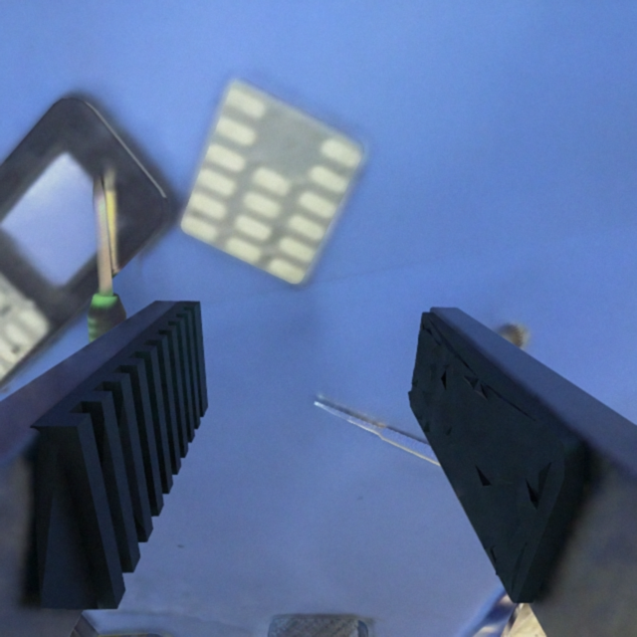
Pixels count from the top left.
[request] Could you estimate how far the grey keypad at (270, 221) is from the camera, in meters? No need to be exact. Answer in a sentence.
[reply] From where the picture was taken, the grey keypad at (270, 221) is about 0.11 m away.
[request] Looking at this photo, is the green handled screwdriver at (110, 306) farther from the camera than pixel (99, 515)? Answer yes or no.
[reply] Yes
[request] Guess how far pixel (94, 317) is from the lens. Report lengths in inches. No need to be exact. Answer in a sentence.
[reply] In this image, the depth of pixel (94, 317) is roughly 4 in.
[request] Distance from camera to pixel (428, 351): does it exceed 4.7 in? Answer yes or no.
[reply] No
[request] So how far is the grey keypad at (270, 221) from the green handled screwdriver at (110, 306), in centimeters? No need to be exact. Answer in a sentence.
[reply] A string stretched from the grey keypad at (270, 221) to the green handled screwdriver at (110, 306) would measure 6 cm.
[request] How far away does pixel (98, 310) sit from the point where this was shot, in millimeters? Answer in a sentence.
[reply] Pixel (98, 310) has a depth from the camera of 111 mm.
